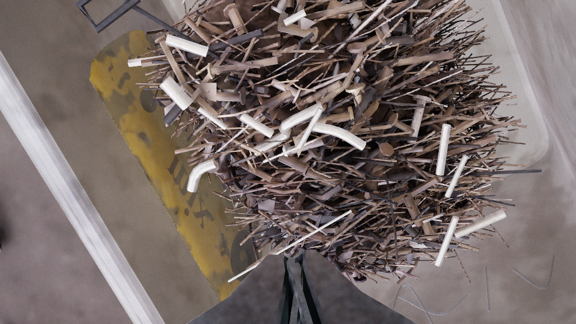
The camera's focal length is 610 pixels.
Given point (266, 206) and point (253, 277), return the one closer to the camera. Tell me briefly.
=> It's point (253, 277).
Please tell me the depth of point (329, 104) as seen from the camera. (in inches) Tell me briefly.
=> Close to 6.9 inches.
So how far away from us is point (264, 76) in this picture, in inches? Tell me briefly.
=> Maybe 6.9 inches.
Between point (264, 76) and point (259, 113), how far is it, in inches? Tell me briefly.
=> It's about 0.4 inches.
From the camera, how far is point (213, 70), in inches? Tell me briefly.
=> Looks like 6.7 inches.
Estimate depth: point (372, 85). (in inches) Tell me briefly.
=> Depth: 6.8 inches.
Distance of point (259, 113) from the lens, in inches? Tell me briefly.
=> 6.9 inches, roughly.
